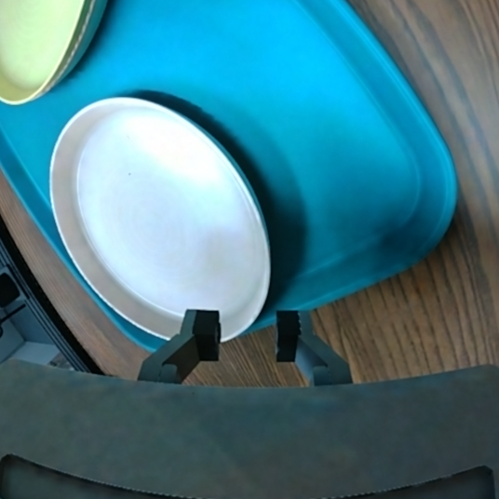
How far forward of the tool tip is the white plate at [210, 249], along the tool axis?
0.071 meters.

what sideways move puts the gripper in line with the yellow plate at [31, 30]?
Left: 0.167 meters.

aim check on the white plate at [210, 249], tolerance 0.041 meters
Yes.

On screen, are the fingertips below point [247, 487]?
No.

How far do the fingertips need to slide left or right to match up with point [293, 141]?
Right: 0.023 meters.

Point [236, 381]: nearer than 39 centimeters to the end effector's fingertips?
Yes.

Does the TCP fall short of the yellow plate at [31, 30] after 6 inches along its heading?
No.

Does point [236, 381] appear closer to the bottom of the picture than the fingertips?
Yes.

